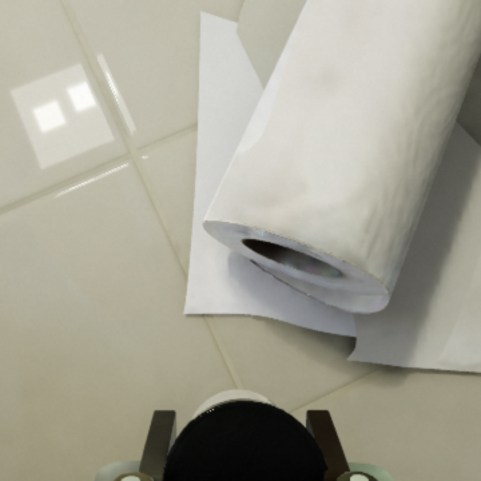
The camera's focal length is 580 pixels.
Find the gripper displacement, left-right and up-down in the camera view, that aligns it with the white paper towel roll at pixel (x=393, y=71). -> 6.0 centimetres right and 11.9 centimetres up.
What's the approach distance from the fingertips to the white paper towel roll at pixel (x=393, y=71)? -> 6.1 centimetres.
